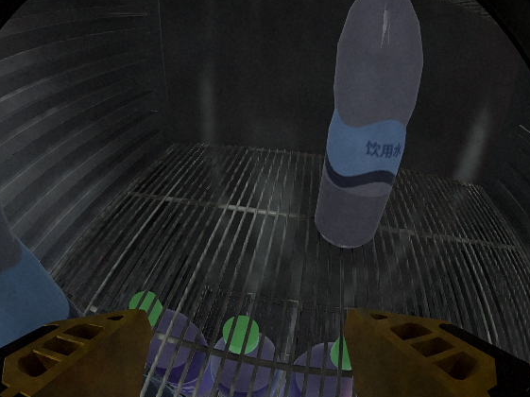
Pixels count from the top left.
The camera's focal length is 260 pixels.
What does the arm have to do, in the gripper's frame, to bring its fingertips to the water bottle seen at [363, 140]?
=> Head 2.8 inches to the right, 2.4 inches up and 3.1 inches forward.
What movement along the gripper's own three axes takes its tips to the wire shelf seen at [177, 340]?
=> 1.8 inches to the left, 2.3 inches down and 1.5 inches forward in the gripper frame.
Figure out the distance from the fingertips to the surface at [410, 29].
=> It's 6.6 inches.
what move, relative to the hand itself, reaches the surface at [366, 67]
=> Estimate: 2.6 inches to the right, 4.1 inches up and 2.7 inches forward.
tool tip to the surface at [208, 308], distance please
=> About 3.2 inches straight-line.
